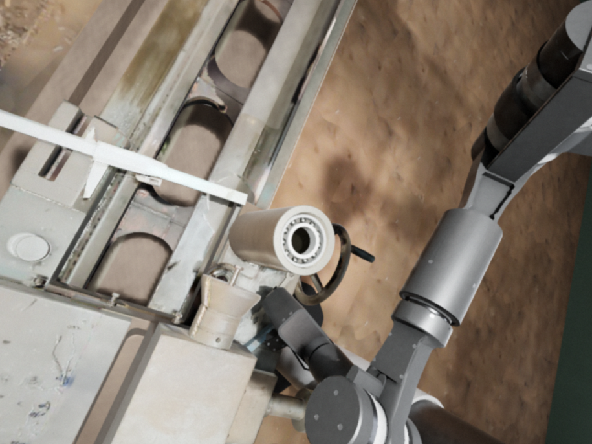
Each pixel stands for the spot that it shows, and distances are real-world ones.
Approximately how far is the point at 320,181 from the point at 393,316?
1232 mm

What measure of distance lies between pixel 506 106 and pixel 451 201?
1853 millimetres

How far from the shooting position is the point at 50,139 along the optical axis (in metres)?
0.38

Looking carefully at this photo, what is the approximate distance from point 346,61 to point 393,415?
5.565ft

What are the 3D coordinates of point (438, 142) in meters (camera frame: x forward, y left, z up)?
(1.905, -0.924, 0.511)

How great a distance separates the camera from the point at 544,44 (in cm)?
25.3

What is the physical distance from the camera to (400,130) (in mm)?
1748

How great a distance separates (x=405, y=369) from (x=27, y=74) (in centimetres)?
135.1

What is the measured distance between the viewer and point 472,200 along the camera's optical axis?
1.020 feet

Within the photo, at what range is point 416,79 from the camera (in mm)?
1831

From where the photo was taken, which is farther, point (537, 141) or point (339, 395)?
point (537, 141)

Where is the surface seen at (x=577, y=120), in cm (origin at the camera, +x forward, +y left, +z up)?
(22.6, -21.7, 7.8)

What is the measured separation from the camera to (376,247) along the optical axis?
63.87 inches

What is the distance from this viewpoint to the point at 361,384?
0.24 m

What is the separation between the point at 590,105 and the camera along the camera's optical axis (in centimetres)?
21.3

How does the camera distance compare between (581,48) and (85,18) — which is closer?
(581,48)
